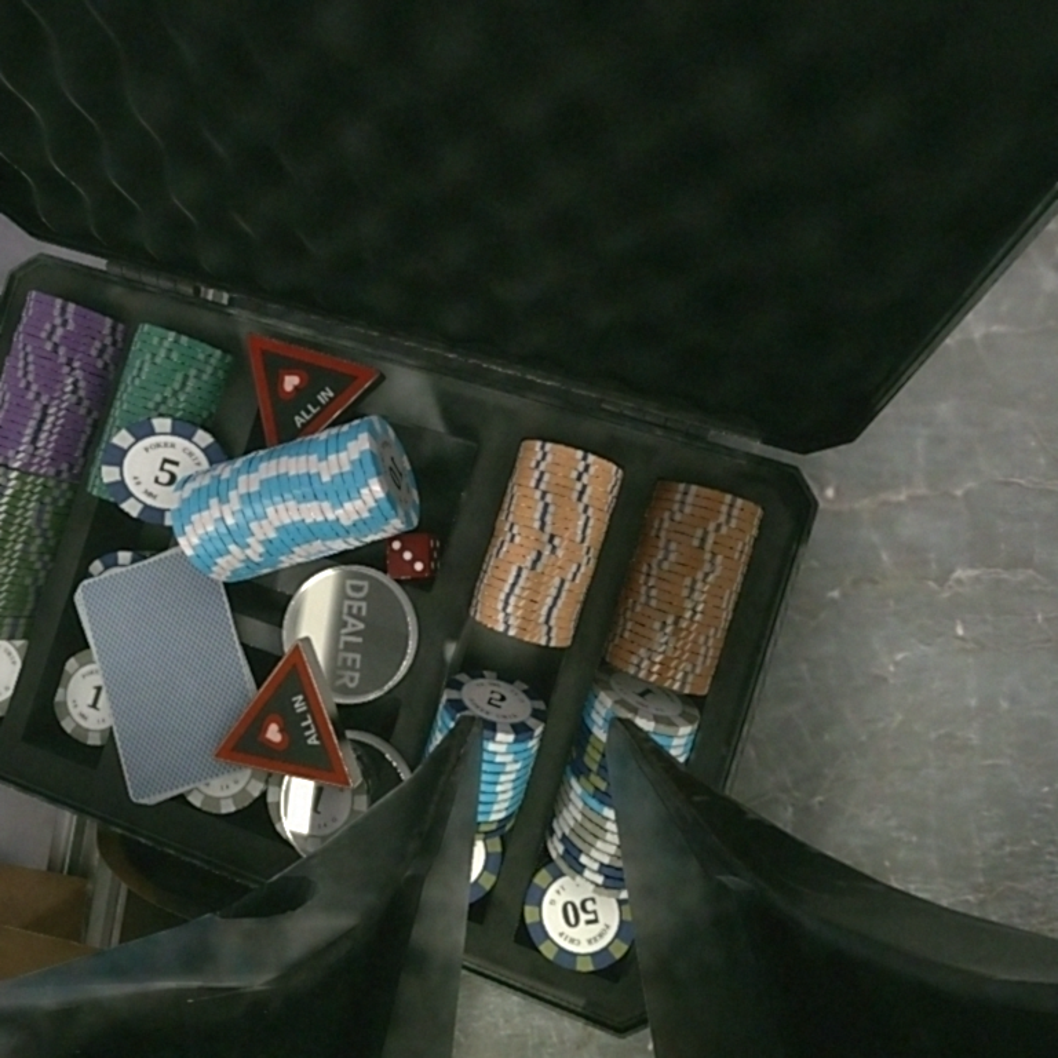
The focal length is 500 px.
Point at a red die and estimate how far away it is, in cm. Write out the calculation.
Location: (426, 550)
Endpoints: (387, 555), (440, 555)
Size in pixels = 440 - 387 = 53 px
Physical size ≈ 2.0 cm
Distance from the camera = focal length · physical size / size in pixels = 500 · 2.0 / 53 = 18.9 cm
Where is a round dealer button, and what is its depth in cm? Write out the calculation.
Location: (354, 599)
Endpoints: (306, 582), (400, 677)
Size in pixels = √((400 - 306)² + (677 - 582)²) = 134 px
Physical size ≈ 5.0 cm
Distance from the camera = focal length · physical size / size in pixels = 500 · 5.0 / 134 = 18.7 cm
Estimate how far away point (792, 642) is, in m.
0.222
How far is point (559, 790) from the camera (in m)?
0.178
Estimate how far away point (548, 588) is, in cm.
16.7
